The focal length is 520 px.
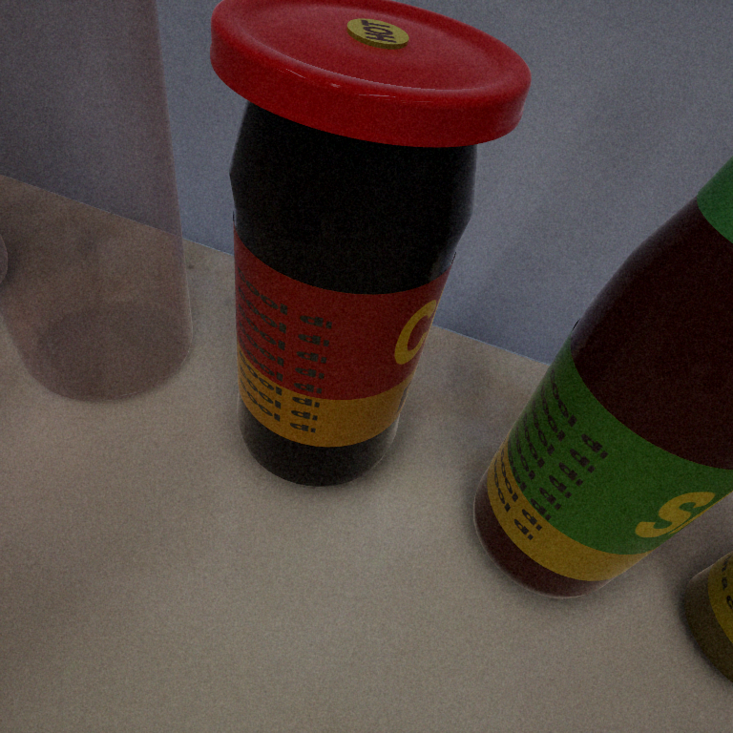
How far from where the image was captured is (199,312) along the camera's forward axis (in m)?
0.235

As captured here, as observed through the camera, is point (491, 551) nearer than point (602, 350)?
No

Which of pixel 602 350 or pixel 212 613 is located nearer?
pixel 602 350

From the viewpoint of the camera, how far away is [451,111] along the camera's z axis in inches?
3.46

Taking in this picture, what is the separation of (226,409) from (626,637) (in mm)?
159

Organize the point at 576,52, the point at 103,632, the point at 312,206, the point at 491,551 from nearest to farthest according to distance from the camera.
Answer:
the point at 312,206
the point at 103,632
the point at 491,551
the point at 576,52

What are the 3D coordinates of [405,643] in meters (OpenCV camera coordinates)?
(0.012, 0.083, 0.154)

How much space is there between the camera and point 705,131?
19.3 centimetres

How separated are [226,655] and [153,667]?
0.063ft

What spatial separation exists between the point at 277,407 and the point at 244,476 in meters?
0.043

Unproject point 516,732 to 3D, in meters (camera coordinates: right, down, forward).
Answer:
(0.042, 0.101, 0.143)

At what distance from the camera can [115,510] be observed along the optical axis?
0.167 m

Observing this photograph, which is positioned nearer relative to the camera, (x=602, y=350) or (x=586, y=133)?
(x=602, y=350)

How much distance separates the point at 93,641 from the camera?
0.464ft

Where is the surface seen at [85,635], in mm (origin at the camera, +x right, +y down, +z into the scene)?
(-77, 74, 142)

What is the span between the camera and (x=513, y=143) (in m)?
0.217

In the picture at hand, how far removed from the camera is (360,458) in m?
0.174

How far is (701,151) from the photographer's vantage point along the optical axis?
0.198 metres

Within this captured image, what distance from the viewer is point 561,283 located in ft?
0.828

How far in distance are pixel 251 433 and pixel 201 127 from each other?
0.172m

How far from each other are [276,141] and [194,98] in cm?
18.3

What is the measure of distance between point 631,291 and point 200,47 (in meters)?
0.221

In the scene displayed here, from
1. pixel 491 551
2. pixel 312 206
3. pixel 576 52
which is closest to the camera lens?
pixel 312 206
